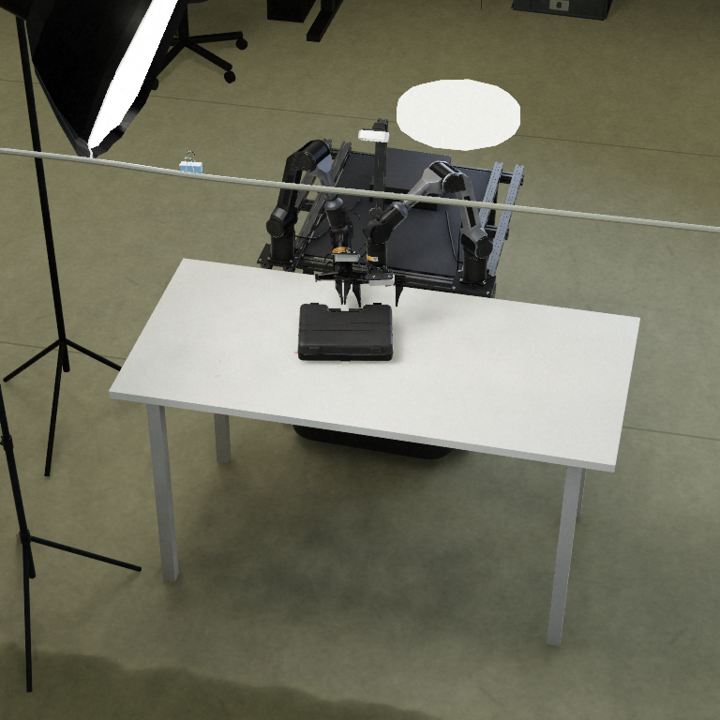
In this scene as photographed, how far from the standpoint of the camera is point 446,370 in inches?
172.23

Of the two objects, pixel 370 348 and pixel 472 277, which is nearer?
pixel 370 348

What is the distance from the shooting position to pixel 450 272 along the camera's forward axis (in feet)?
15.854

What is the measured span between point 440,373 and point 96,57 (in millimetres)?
1384

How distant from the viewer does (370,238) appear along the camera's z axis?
439.9 centimetres

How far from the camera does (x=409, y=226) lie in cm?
504.0

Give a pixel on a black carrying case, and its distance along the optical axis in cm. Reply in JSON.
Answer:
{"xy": [352, 327], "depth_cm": 443.8}

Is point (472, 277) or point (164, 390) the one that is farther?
point (472, 277)

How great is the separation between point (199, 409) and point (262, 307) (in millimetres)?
485

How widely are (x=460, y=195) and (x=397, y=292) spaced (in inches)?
13.26

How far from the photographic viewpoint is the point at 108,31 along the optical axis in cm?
352.4

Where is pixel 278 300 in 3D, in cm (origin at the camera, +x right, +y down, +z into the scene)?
(-24.3, -17.9, 464.7)

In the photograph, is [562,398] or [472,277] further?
[472,277]

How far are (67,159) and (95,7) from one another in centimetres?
36.2

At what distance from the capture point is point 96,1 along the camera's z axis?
11.653 ft

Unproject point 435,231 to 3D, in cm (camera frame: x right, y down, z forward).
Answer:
(24.5, -41.8, 502.2)

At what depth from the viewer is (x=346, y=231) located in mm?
4600

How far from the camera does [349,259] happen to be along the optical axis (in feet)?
14.819
